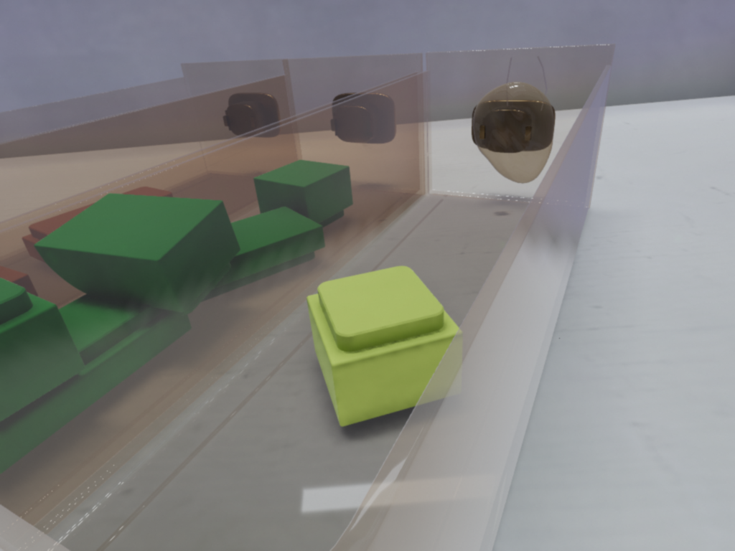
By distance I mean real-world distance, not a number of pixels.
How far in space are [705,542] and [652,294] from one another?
0.089m

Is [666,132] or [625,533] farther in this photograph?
[666,132]

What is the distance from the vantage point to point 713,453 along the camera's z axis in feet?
0.338

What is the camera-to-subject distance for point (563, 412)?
0.117 meters

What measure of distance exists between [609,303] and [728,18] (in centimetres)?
40.7

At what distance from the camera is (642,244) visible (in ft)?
0.621

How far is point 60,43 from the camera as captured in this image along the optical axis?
0.396 metres

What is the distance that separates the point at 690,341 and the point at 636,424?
0.041m

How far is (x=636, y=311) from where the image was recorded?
0.150 meters

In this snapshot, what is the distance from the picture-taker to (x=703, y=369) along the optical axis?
126 mm

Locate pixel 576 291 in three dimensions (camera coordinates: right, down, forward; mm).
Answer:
(72, 6, 163)

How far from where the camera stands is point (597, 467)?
0.102 meters

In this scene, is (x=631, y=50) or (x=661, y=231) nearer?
(x=661, y=231)

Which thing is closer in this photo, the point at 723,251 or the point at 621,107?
the point at 723,251

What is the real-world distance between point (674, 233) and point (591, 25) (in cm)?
29.2

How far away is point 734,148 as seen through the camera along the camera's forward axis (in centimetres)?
28.6

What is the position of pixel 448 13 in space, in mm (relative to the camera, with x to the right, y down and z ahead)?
(67, -218, 395)
